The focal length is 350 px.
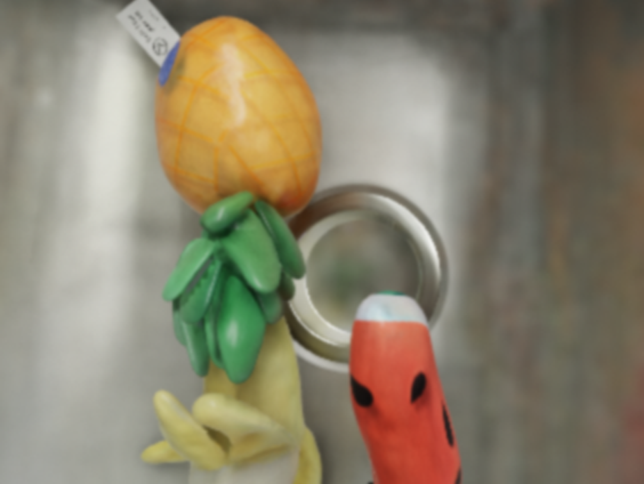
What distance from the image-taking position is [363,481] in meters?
0.212

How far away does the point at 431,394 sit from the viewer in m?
0.119

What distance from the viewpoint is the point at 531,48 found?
0.648 feet

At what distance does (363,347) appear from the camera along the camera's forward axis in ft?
0.374

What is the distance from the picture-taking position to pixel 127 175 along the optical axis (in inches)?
10.54

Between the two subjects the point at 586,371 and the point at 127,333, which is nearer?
the point at 586,371

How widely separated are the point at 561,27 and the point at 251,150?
7.15 inches

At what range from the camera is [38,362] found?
0.799ft

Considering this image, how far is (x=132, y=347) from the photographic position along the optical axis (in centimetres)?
25.6

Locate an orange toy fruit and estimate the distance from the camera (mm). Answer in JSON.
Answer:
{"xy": [251, 161], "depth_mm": 169}

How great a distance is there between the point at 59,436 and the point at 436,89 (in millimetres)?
310

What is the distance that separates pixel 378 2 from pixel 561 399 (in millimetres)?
266

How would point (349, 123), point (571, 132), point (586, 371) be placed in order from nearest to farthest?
point (586, 371) → point (571, 132) → point (349, 123)

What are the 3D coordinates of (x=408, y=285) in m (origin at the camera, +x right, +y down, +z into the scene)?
(0.069, 0.033, 0.252)

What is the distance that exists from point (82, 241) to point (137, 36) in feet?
0.407

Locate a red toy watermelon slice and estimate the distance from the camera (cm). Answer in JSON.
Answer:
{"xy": [395, 399], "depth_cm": 11.2}

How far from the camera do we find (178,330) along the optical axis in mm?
167

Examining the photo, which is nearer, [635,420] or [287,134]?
[635,420]

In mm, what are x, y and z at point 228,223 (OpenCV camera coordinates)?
(-32, -6, 155)
